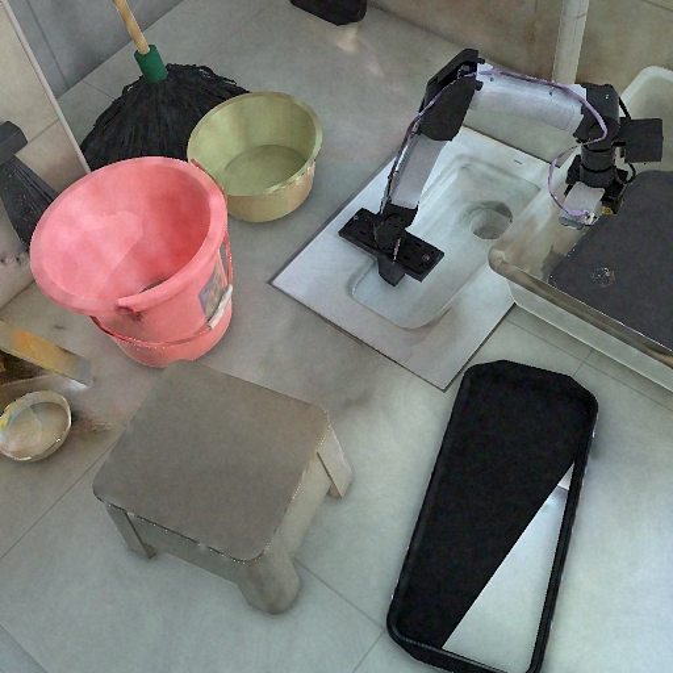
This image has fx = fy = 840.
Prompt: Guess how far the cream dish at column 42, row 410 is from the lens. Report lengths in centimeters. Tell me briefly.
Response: It's 161 cm away.

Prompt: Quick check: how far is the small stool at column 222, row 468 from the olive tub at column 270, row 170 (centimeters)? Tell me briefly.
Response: Roughly 84 cm.

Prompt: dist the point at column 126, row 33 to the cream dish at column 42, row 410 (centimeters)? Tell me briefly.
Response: 107 cm

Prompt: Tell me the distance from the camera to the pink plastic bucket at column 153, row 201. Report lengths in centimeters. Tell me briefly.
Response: 161 cm or so.

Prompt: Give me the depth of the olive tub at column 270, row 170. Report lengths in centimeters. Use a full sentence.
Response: The camera is 189 cm from the olive tub at column 270, row 170.

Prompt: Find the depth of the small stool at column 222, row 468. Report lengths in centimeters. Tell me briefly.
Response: The depth is 127 cm.

